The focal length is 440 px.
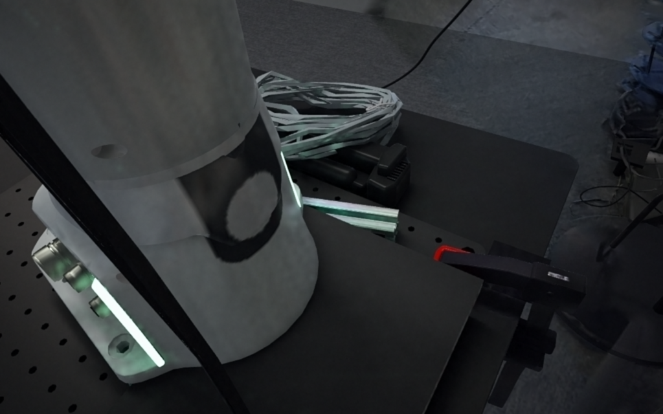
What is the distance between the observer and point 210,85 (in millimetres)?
177

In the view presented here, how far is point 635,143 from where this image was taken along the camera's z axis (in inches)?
51.85

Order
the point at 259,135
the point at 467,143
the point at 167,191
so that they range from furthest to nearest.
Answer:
the point at 467,143 > the point at 259,135 > the point at 167,191

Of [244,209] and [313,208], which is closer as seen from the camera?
[244,209]

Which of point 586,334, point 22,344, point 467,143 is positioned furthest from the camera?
point 586,334

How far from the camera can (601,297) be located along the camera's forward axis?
1.08 m

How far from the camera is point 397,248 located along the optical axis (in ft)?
1.07

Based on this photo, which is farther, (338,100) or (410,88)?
(410,88)

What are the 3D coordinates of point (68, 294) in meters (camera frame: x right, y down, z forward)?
(-0.186, 0.062, 0.309)

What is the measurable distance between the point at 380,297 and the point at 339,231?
6.5cm

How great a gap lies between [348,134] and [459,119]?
135.5cm

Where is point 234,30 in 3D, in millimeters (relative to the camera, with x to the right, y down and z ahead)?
(-41, -75, 185)

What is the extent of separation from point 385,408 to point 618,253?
1166mm

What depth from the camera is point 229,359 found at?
275 mm

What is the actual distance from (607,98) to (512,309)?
1.68 metres

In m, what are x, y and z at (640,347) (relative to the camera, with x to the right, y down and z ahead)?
(0.707, 0.321, 1.000)

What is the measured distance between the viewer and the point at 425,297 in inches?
11.68

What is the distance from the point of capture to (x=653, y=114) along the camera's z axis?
4.728ft

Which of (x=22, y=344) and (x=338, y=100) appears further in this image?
(x=338, y=100)

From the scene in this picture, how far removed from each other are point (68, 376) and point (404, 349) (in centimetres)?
24.0

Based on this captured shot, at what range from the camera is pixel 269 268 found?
25.9 centimetres

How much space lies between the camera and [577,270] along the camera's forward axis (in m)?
1.14

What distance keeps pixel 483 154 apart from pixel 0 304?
0.46m
